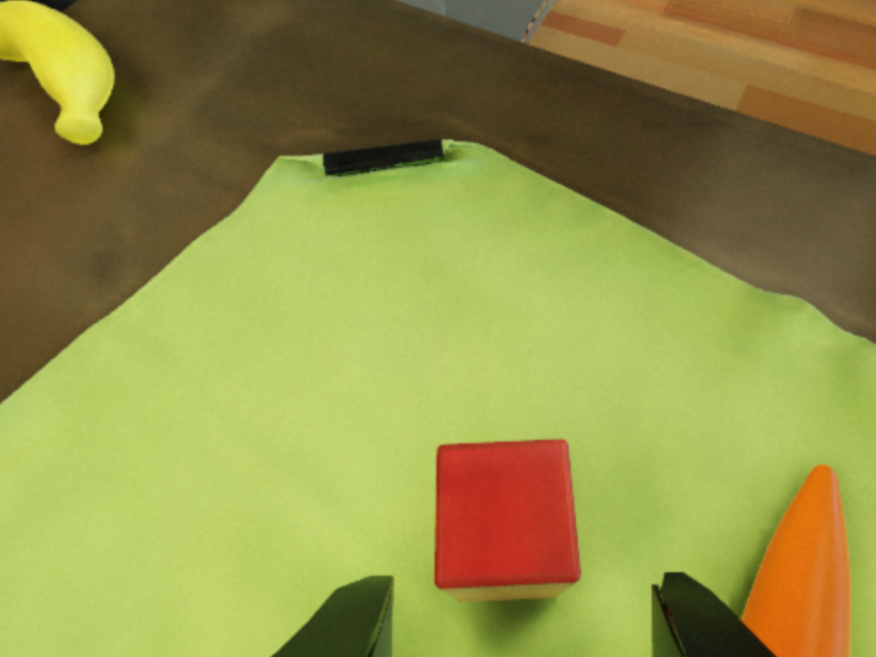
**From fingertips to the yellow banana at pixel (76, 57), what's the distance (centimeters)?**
27.7

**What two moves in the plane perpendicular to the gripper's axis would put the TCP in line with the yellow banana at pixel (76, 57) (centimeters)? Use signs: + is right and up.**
[-18.6, 15.3]

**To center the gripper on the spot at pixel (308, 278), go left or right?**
left

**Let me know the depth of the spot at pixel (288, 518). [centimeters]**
17.9

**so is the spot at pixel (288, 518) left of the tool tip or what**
Yes

